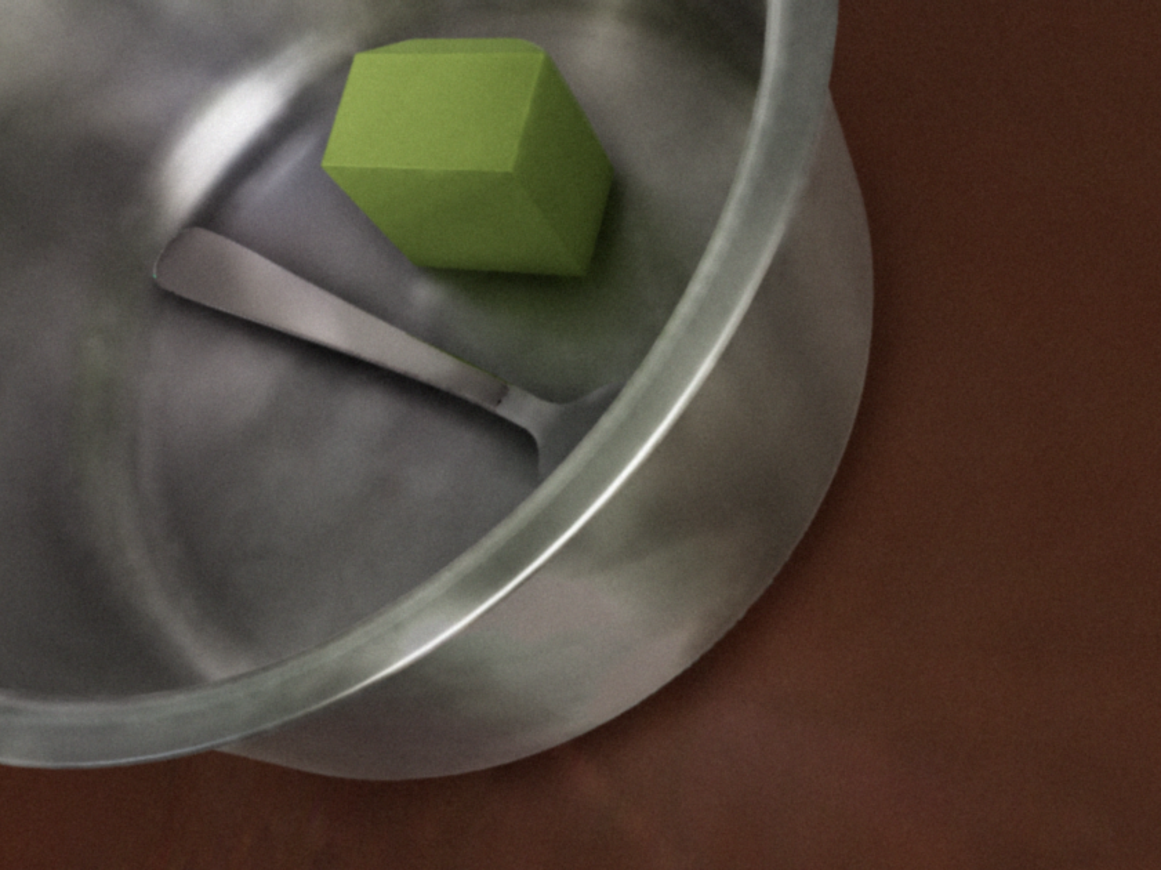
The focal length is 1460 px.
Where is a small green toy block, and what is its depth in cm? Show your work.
Pixel: (447, 126)
Endpoints: (327, 143), (611, 161)
Span in pixels = √((611 - 327)² + (161 - 143)²) = 285 px
Actual span ≈ 4.5 cm
Depth = focal length × actual span / span in pixels = 1460 × 4.5 / 285 = 23.1 cm
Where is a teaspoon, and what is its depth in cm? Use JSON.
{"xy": [315, 315], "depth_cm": 24.2}
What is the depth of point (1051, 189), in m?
0.214
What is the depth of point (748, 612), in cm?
21.2
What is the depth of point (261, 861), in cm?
22.9
